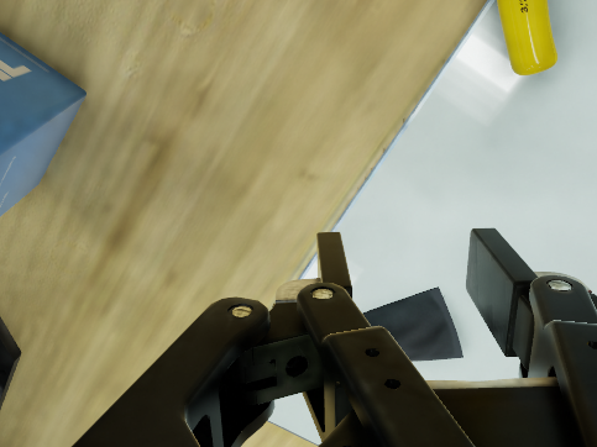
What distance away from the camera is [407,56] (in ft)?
0.64

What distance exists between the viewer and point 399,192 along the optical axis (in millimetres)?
214

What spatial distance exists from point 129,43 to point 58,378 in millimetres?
177

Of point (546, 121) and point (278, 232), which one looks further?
point (278, 232)

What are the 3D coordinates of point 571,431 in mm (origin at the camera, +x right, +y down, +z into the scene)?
(43, 32, 86)

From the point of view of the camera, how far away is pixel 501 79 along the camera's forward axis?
0.628 feet

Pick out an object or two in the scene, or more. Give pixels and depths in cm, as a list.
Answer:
- yellow hex key [522, 37]: 17.2 cm

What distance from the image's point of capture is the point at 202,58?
0.20m

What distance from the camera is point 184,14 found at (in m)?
0.20

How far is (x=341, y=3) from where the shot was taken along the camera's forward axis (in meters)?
0.19

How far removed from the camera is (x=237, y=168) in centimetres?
22.2

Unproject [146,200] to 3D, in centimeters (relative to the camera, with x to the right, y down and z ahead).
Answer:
(-6.4, -1.0, 23.2)

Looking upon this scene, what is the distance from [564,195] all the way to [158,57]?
0.16 m

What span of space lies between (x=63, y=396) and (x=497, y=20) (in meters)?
0.27

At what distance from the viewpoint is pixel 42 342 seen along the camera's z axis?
0.28 m

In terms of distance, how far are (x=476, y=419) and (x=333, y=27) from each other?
0.477ft

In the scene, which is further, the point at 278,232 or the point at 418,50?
the point at 278,232
